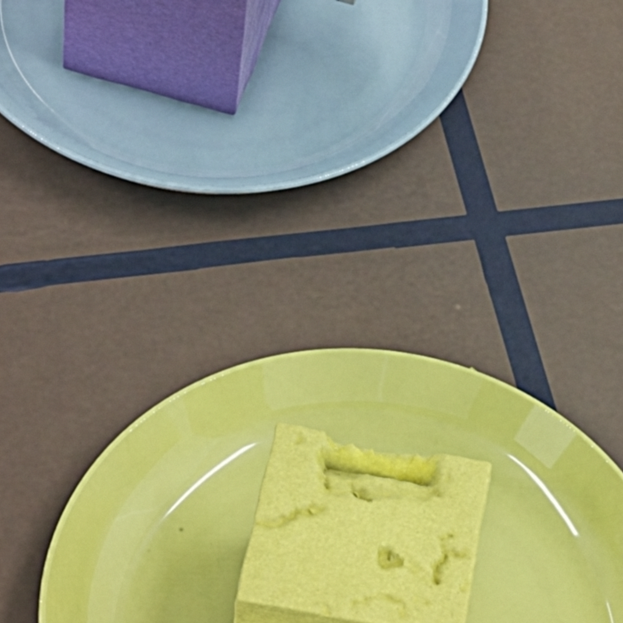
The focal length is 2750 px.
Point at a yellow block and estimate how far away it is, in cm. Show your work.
Pixel: (361, 523)
Opposite edges: (242, 563), (468, 606)
Apparent size = √((468 − 242)² + (606 − 563)²) = 230 px
Actual size ≈ 6.1 cm
Distance = focal length × actual size / apparent size = 2750 × 6.1 / 230 = 72.9 cm
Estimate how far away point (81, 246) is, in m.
0.870
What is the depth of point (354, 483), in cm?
75.8
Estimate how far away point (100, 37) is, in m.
0.887
